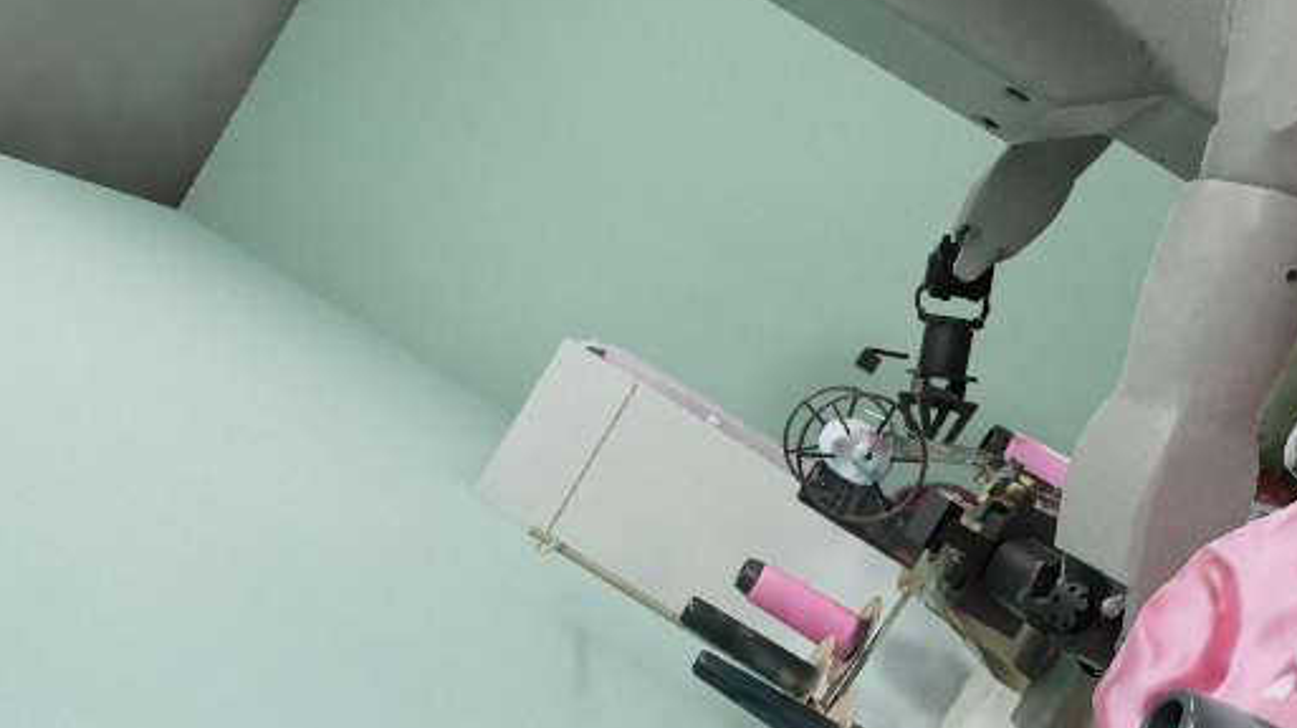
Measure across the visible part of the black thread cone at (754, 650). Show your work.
Physical size ~ 17.1 cm
Edge pixels: (685, 607), (811, 685)
Apparent size = sqrt((811 - 685)**2 + (685 - 607)**2) = 148 px
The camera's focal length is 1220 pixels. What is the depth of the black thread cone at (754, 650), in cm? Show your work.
Depth = focal length * physical size / apparent size = 1220 * 17.1 / 148 = 141.0 cm
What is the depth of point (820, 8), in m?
1.209
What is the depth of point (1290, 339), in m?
0.804
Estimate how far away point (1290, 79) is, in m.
0.771
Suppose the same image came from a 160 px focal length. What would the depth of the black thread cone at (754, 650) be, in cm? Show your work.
Depth = focal length * physical size / apparent size = 160 * 17.1 / 148 = 18.5 cm
